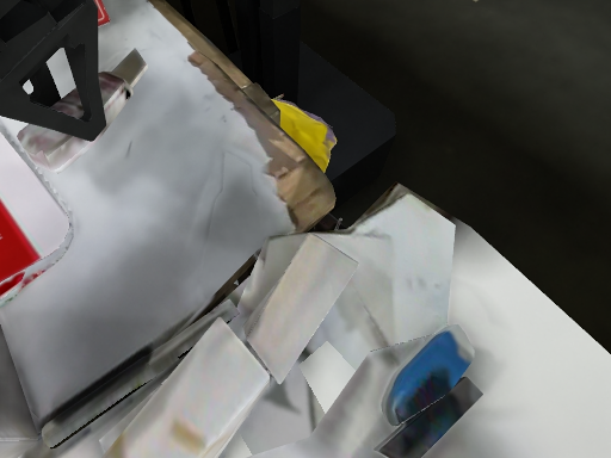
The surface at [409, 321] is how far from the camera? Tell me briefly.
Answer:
21.3 centimetres, roughly.
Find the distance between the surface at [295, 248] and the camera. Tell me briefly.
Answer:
I'd estimate 23.1 centimetres.
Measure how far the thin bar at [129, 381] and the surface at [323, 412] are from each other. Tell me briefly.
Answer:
Close to 10.1 centimetres.
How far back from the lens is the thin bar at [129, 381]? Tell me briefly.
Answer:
The camera is 18.8 centimetres from the thin bar at [129, 381].
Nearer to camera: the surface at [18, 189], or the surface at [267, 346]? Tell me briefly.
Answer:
The nearer one is the surface at [267, 346].
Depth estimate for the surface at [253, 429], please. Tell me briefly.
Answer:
The camera is 18.3 centimetres from the surface at [253, 429].
